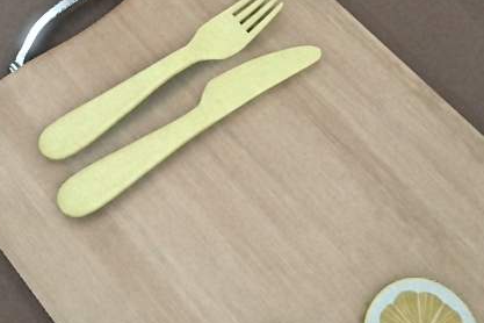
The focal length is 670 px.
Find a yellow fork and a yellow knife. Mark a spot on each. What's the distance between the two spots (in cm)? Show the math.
Yellow fork: at (85, 127), depth: about 36.6 cm
Yellow knife: at (80, 194), depth: about 35.0 cm
Offset in the image plane: about 3.4 cm
Depth offset = 36.6 - 35.0 = 1.6 cm
Total distance = sqrt(offset in the image plane^2 + depth offset^2) = sqrt(3.4^2 + 1.6^2) = 3.8 cm
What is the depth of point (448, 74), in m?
0.409
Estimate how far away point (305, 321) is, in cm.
33.3
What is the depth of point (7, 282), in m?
0.353
